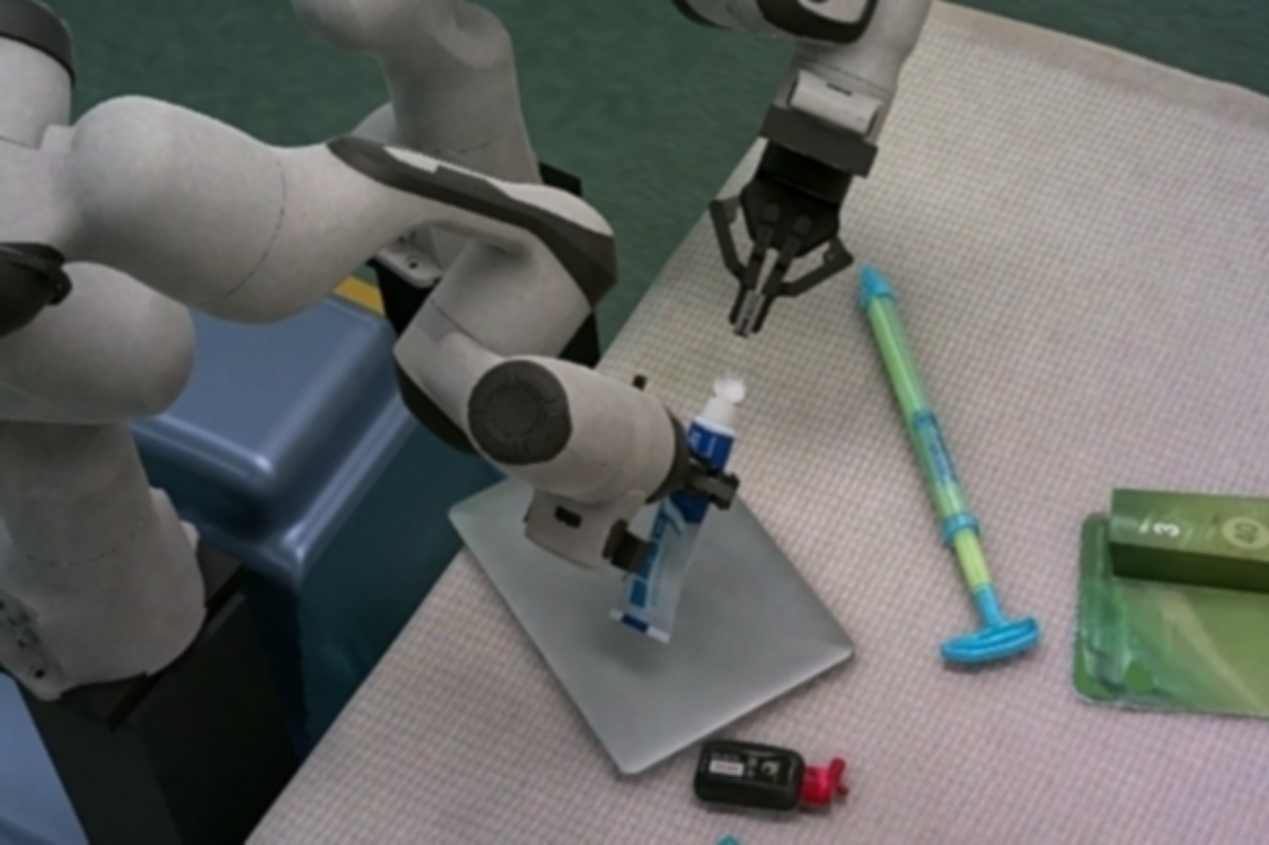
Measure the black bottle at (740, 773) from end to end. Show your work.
Physical span ≈ 8.2 cm
Edge pixels: (696, 768), (803, 782)
Span in the image = √((803 - 696)² + (782 - 768)²) = 108 px
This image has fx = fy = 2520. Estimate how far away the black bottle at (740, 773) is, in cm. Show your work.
Distance from the camera = focal length · physical span / span in the image = 2520 · 8.2 / 108 = 191.3 cm
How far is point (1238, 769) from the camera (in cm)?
191.8
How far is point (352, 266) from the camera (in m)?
1.574
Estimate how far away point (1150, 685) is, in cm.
196.6
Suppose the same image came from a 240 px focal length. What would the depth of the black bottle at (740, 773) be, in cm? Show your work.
Distance from the camera = focal length · physical span / span in the image = 240 · 8.2 / 108 = 18.2 cm
